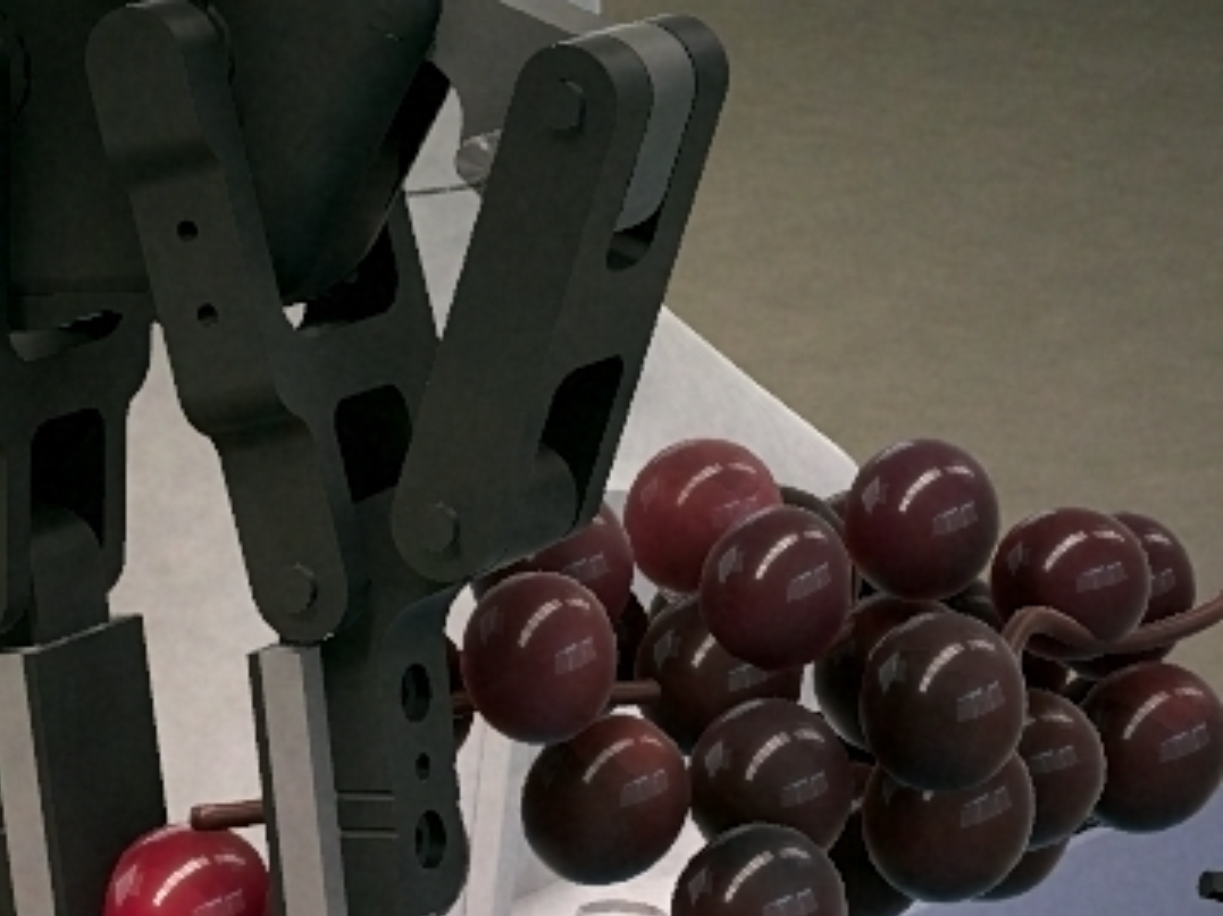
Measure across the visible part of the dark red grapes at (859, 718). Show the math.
Actual span ≈ 5.9 cm
Edges: (744, 446), (937, 901)
Span in the image = √((937 - 744)² + (901 - 446)²) = 494 px
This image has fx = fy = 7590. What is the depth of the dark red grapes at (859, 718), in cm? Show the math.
Distance from the camera = focal length · actual span / span in the image = 7590 · 5.9 / 494 = 90.6 cm
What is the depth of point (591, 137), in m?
0.77
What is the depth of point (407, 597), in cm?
79.5
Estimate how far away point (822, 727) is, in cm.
85.2
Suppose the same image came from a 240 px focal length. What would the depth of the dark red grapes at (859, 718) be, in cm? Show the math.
Distance from the camera = focal length · actual span / span in the image = 240 · 5.9 / 494 = 2.9 cm
